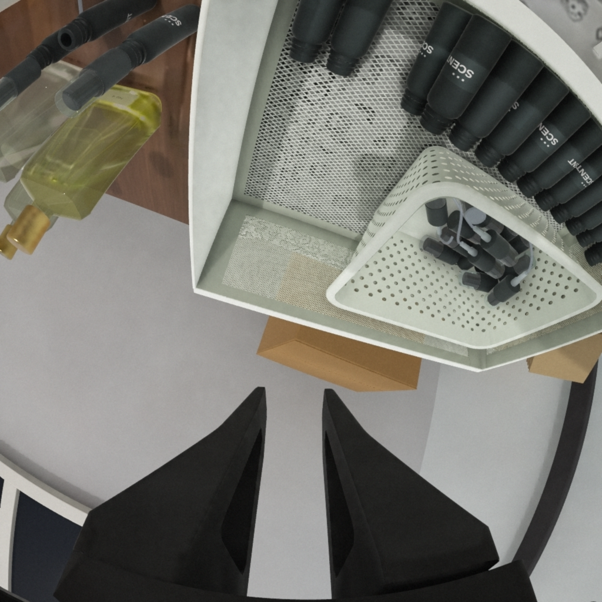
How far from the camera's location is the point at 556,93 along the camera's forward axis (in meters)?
0.100

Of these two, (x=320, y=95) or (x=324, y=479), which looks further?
(x=320, y=95)

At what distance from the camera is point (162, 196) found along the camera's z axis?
36.3 cm

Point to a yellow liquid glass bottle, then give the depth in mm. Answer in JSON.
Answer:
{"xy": [85, 153], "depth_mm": 175}

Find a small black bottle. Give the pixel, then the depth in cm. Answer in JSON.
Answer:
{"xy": [105, 18], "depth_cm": 10.2}

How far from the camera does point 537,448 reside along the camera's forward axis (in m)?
0.538

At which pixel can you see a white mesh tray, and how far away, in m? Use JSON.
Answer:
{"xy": [219, 94], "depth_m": 0.122}

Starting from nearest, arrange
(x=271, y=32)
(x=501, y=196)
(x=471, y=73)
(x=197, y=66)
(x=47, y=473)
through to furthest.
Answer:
(x=197, y=66)
(x=471, y=73)
(x=271, y=32)
(x=501, y=196)
(x=47, y=473)

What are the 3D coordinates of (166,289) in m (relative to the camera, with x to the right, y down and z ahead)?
(-0.398, -0.034, 0.852)

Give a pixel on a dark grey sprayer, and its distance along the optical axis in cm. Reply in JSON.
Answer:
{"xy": [480, 253], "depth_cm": 25.2}

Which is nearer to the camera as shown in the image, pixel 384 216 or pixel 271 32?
pixel 271 32

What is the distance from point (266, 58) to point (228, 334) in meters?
0.774

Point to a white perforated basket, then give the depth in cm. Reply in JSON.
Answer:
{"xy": [409, 207], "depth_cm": 15.4}

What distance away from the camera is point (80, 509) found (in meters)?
0.540

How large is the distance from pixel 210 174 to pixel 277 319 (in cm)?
55.9

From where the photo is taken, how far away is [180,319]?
839 millimetres

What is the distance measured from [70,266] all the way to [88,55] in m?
0.802

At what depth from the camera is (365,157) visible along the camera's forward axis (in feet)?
0.773

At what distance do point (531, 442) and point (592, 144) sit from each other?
0.750 m

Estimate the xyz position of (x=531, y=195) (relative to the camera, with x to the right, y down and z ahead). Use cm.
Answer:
(16.8, -7.7, 17.2)

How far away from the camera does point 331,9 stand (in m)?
0.114

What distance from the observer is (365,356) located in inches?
24.13
